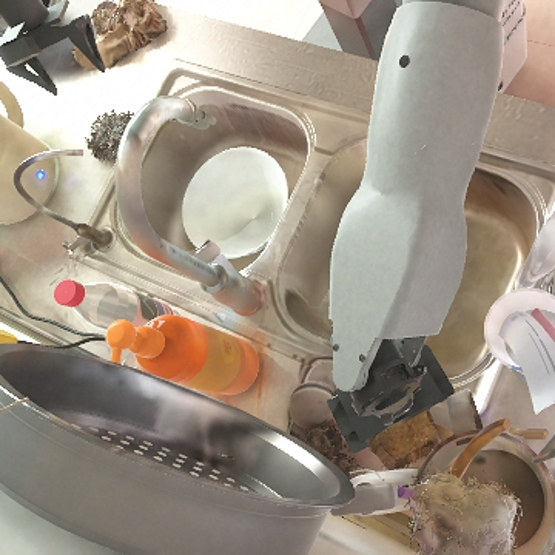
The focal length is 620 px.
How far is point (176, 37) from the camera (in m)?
1.074
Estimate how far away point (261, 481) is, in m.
0.563
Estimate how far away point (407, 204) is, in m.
0.508
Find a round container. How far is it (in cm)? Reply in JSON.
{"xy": [511, 481], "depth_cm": 74.3}
